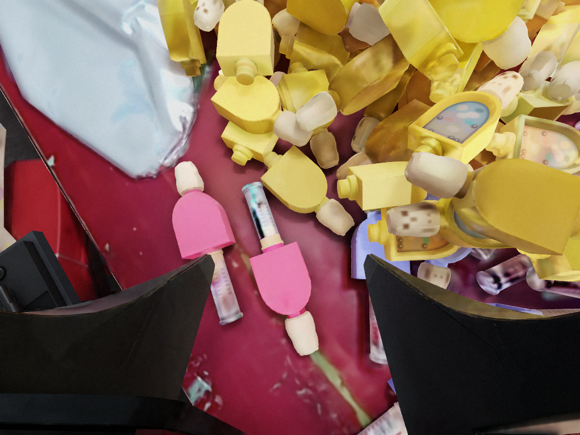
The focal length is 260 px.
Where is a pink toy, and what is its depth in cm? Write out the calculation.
Pixel: (196, 229)
Edge pixels: (179, 163), (232, 321)
Span in pixels = √((232 - 179)² + (321 - 163)²) = 167 px
True span ≈ 17.0 cm
Distance = focal length × true span / span in pixels = 260 × 17.0 / 167 = 26.5 cm
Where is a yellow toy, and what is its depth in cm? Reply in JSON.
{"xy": [436, 45], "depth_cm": 17.6}
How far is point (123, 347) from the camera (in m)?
0.077
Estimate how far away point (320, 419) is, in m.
0.246
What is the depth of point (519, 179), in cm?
16.4
